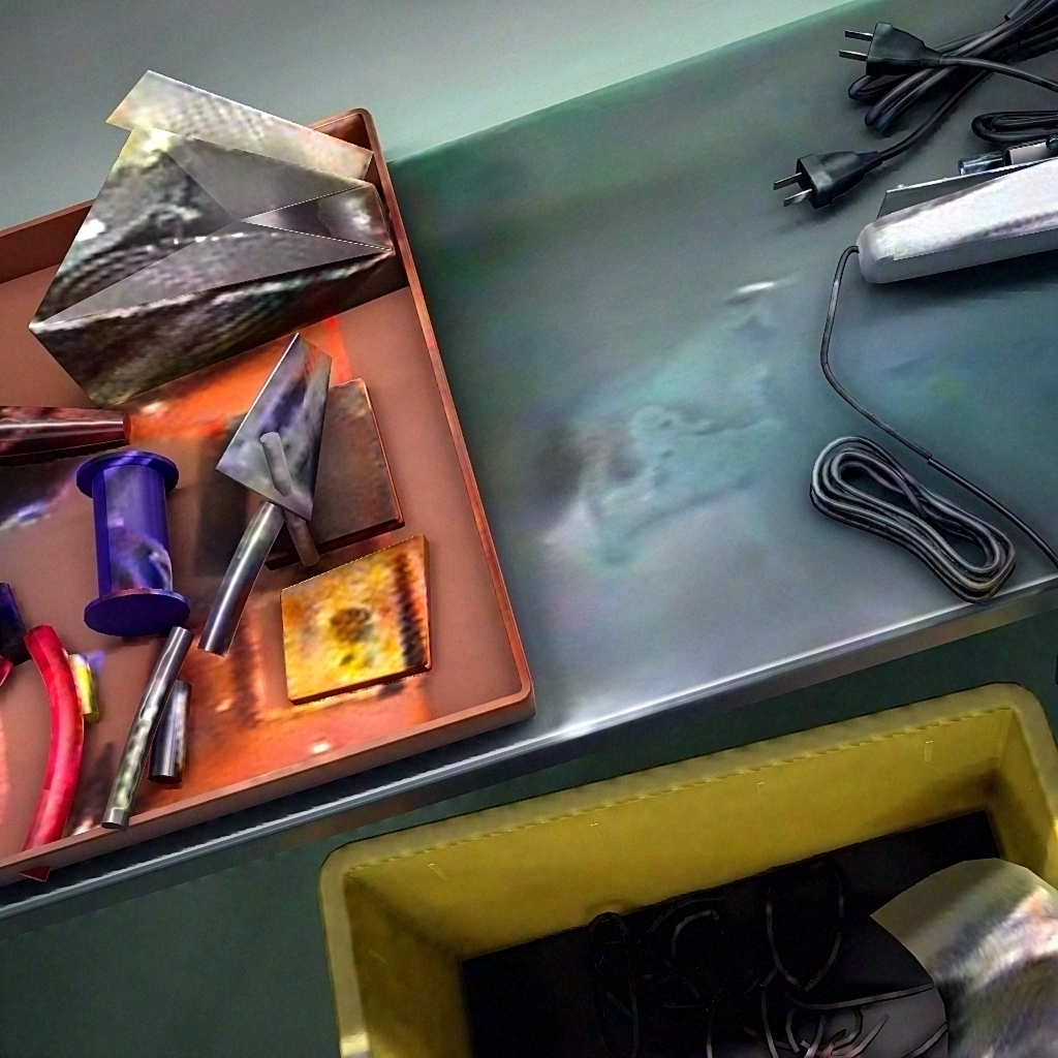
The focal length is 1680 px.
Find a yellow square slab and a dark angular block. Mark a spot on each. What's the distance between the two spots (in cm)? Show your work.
Yellow square slab: pixel (339, 618), depth ~ 86.5 cm
Dark angular block: pixel (170, 222), depth ~ 89.5 cm
Gap across the image ~ 22.9 cm
Depth gap = 89.5 - 86.5 = 3.0 cm
Distance = sqrt(gap across the image**2 + depth gap**2) = sqrt(22.9**2 + 3.0**2) = 23.1 cm
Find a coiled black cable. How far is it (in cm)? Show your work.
Position in the image: (937, 552)
Opposite edges: (817, 457), (1005, 582)
Span in pixels = sqrt((1005 - 817)**2 + (582 - 457)**2) = 226 px
Physical span ~ 11.1 cm
Depth = focal length * physical span / span in pixels = 1680 * 11.1 / 226 = 82.5 cm
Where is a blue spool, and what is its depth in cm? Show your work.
Position in the image: (115, 486)
Opposite edges: (128, 450), (138, 636)
Span in pixels = sqrt((138 - 128)**2 + (636 - 450)**2) = 186 px
Physical span ~ 9.8 cm
Depth = focal length * physical span / span in pixels = 1680 * 9.8 / 186 = 88.5 cm
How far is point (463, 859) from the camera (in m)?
1.17
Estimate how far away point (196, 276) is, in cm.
89.8
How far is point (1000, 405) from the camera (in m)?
0.86
